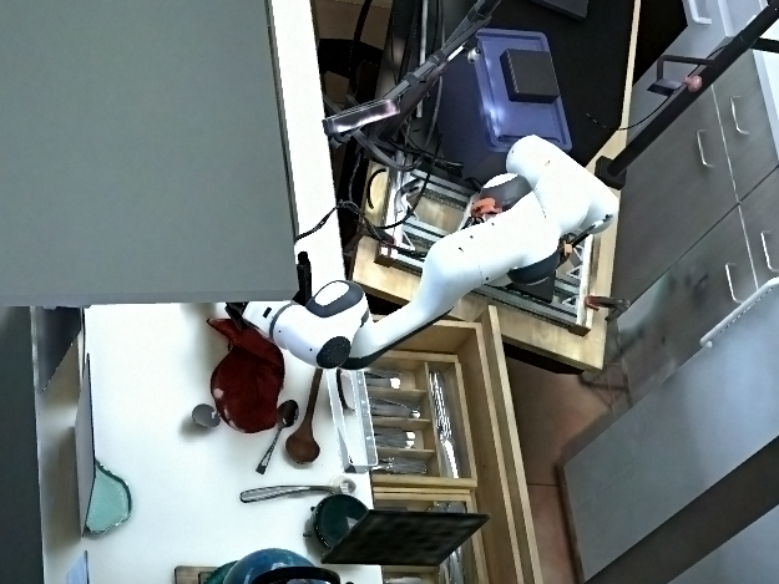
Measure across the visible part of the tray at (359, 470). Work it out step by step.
Physical size ~ 7.2 cm
Opposite edges: (334, 423), (371, 417)
Apparent size = sqrt((371 - 334)**2 + (423 - 417)**2) = 37 px
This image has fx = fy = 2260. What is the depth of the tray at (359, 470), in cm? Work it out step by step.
Depth = focal length * physical size / apparent size = 2260 * 7.2 / 37 = 439.8 cm
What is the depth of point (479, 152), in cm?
486.2
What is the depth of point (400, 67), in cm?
508.7
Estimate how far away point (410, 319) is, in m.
4.25
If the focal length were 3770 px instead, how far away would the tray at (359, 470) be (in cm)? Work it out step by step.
Depth = focal length * physical size / apparent size = 3770 * 7.2 / 37 = 733.6 cm
